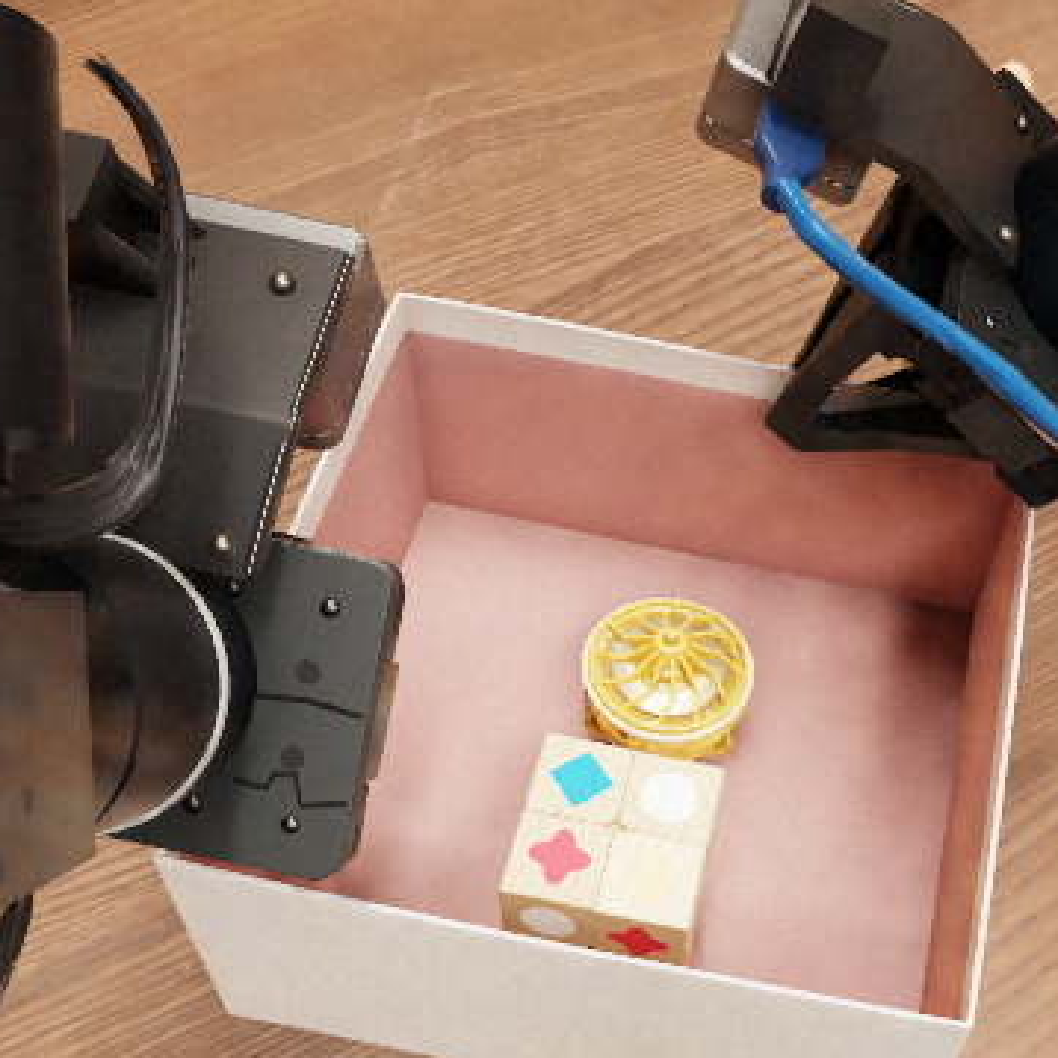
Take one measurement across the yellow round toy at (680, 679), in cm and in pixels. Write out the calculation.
Real size ≈ 5.1 cm
Opposite edges: (582, 660), (750, 693)
Size in pixels = √((750 − 582)² + (693 − 660)²) = 171 px
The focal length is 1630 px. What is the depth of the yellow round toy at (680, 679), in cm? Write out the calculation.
Distance = focal length × real size / size in pixels = 1630 × 5.1 / 171 = 48.6 cm
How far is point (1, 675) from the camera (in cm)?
17.9
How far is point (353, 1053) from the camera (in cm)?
50.5
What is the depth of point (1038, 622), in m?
0.618
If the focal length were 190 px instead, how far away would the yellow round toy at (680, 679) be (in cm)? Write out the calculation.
Distance = focal length × real size / size in pixels = 190 × 5.1 / 171 = 5.7 cm
